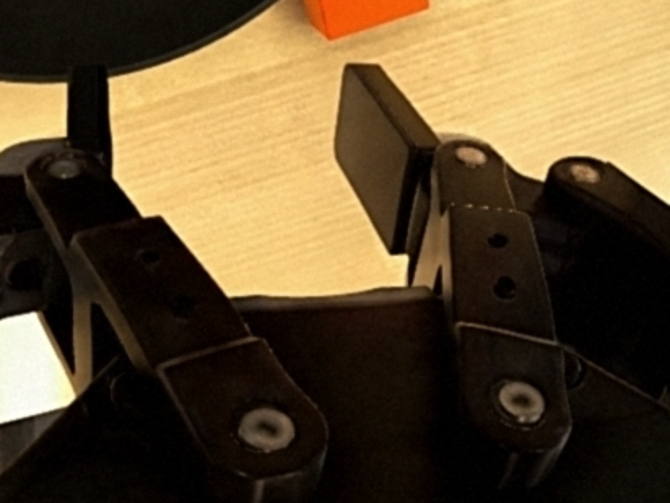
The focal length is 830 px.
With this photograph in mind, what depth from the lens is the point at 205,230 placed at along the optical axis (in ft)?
1.005

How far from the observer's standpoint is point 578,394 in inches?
3.63

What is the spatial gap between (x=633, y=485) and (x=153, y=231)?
6.0 centimetres

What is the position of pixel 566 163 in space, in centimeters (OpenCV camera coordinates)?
(3.9, -1.4, 13.5)

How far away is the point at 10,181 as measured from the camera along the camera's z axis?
0.379 ft

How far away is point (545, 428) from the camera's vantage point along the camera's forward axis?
0.079m

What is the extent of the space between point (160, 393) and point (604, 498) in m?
0.046

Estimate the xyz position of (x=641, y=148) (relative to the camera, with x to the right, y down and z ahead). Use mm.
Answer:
(137, -41, 351)

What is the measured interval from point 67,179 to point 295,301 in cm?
3.6

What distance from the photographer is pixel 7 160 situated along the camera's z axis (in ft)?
0.394

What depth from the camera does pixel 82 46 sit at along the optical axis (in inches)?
7.95

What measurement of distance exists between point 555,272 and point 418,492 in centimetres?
6.5

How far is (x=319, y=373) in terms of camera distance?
0.089 meters

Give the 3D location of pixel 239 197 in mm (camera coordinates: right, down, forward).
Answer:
(-35, -20, 303)

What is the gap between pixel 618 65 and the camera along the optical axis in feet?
1.061

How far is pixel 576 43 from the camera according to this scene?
0.311 metres
